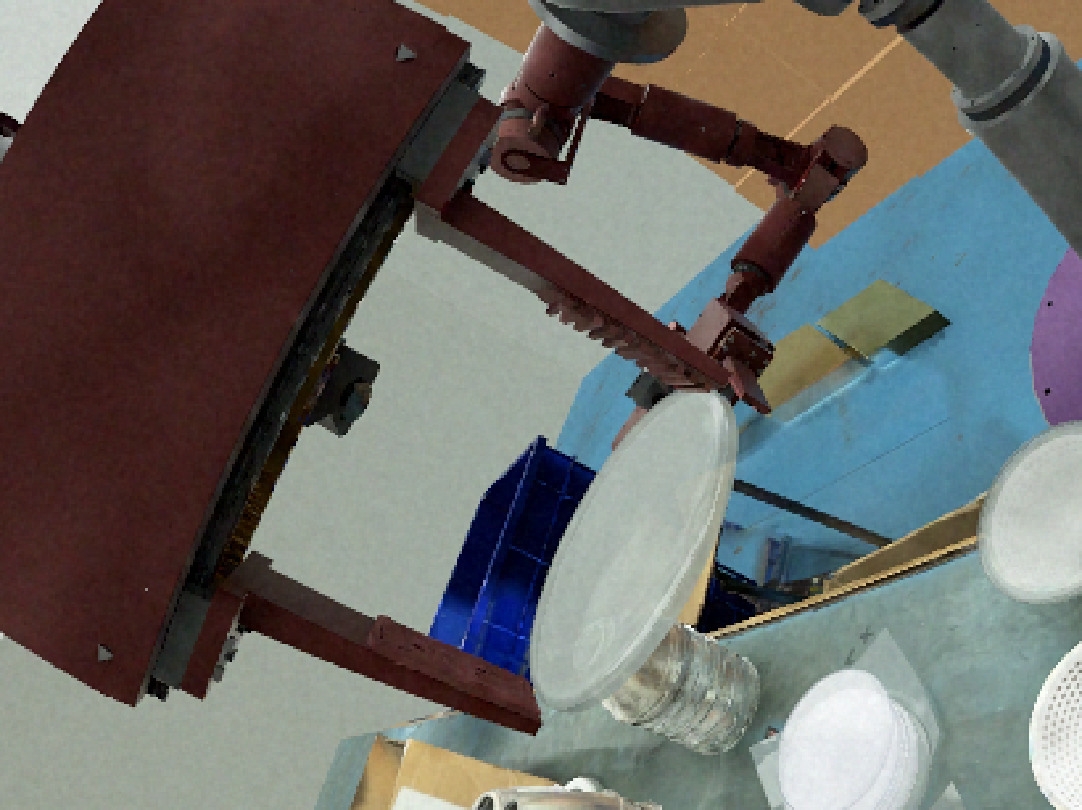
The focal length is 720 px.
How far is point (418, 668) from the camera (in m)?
0.155
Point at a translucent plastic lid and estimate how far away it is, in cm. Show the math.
Location: (610, 626)
Endpoints: (554, 709), (714, 390)
Span in the image = √((714 − 554)² + (709 − 390)²) = 357 px
Actual span ≈ 8.1 cm
Distance from the camera = focal length × actual span / span in the image = 720 × 8.1 / 357 = 16.3 cm
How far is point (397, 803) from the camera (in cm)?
56.4
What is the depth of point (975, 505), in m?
1.010
